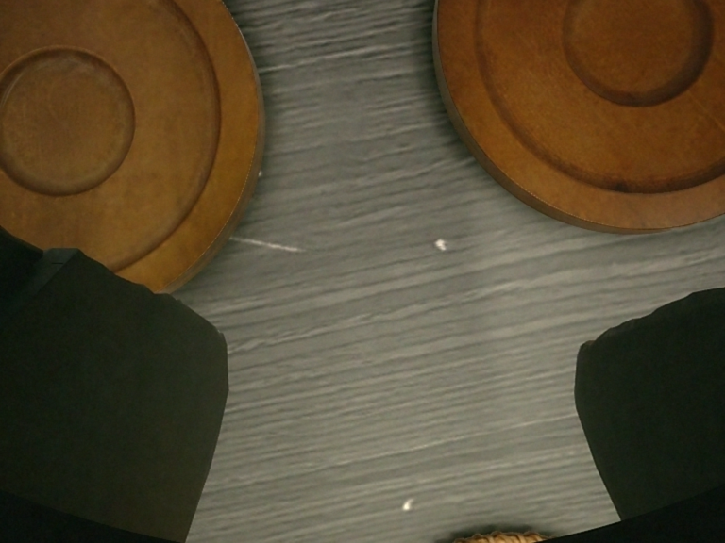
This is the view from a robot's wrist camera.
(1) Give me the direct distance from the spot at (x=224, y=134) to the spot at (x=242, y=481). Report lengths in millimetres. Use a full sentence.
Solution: The distance of the spot at (x=224, y=134) from the spot at (x=242, y=481) is about 95 millimetres.
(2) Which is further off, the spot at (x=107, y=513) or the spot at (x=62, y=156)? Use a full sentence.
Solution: When the spot at (x=107, y=513) and the spot at (x=62, y=156) are compared by camera distance, the farther is the spot at (x=62, y=156).
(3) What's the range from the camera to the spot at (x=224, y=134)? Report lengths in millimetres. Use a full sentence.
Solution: The camera sees the spot at (x=224, y=134) at a depth of 187 millimetres.
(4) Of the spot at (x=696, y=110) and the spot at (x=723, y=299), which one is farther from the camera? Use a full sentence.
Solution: Checking the spot at (x=723, y=299) against the spot at (x=696, y=110), the farther from the camera turns out to be the spot at (x=696, y=110).
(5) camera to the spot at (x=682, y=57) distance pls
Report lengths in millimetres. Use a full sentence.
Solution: In camera coordinates, the spot at (x=682, y=57) has a depth of 194 millimetres.
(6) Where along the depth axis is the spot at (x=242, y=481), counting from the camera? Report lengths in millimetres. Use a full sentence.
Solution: The camera sees the spot at (x=242, y=481) at a depth of 196 millimetres.
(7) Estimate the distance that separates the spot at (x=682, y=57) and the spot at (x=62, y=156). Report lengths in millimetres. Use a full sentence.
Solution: The vector from the spot at (x=682, y=57) to the spot at (x=62, y=156) has a length of 173 millimetres.
